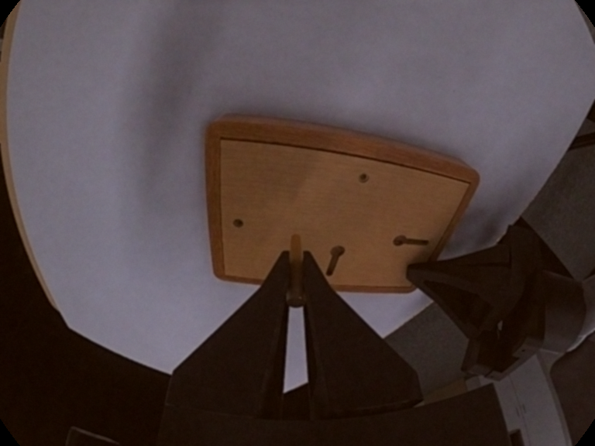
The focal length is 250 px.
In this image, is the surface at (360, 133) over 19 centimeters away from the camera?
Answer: No
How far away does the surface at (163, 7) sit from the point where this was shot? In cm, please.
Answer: 8.4
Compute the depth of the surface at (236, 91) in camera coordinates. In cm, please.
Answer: 12.0
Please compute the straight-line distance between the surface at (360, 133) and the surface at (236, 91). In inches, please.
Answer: 2.9
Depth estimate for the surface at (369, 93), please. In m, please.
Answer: 0.121
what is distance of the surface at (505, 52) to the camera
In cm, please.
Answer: 9.2
